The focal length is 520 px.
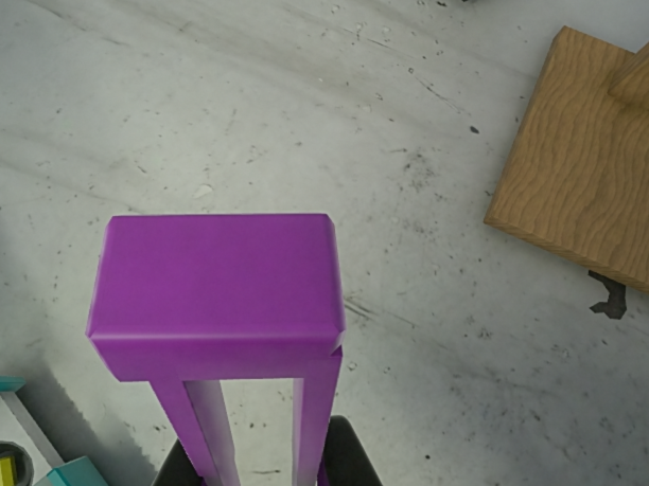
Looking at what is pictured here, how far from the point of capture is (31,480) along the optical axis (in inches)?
8.29

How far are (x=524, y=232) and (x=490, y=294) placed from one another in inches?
1.46

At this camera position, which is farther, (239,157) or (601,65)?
(601,65)

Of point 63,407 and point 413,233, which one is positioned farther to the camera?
point 413,233

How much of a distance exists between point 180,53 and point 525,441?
0.28 meters

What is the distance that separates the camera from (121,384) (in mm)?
252

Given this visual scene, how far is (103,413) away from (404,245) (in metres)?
0.18

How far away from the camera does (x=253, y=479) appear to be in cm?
24.8

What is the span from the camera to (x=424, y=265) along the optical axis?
0.941ft

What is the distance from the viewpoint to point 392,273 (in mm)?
284

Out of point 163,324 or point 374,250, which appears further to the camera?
point 374,250

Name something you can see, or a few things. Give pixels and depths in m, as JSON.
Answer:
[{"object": "tweezers", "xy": [168, 284], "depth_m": 0.043}]

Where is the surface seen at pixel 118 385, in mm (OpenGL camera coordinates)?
(-104, -72, -251)

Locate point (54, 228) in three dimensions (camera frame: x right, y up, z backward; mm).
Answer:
(-146, 8, -269)

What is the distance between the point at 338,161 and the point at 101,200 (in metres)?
0.13

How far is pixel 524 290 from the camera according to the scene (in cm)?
28.9

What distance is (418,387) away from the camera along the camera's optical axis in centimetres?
26.9

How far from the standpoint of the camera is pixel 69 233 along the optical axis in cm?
26.9
